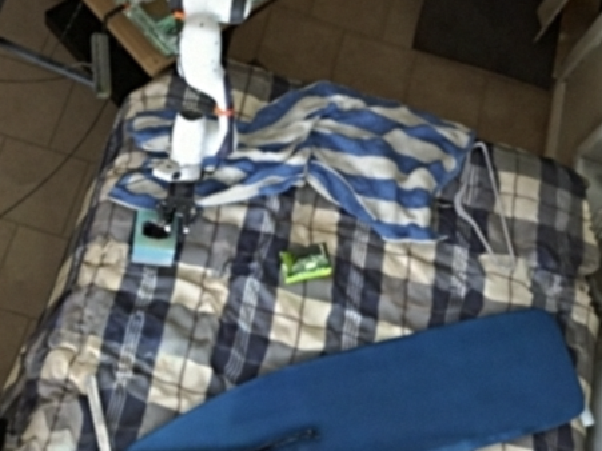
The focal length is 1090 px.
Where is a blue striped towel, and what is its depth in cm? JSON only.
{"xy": [313, 139], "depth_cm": 334.4}
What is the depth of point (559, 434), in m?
3.098
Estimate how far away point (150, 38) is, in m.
3.309
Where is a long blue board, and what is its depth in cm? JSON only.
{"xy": [518, 382], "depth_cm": 310.6}
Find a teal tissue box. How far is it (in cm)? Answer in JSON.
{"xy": [156, 251], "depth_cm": 298.5}
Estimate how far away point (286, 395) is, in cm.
296.3
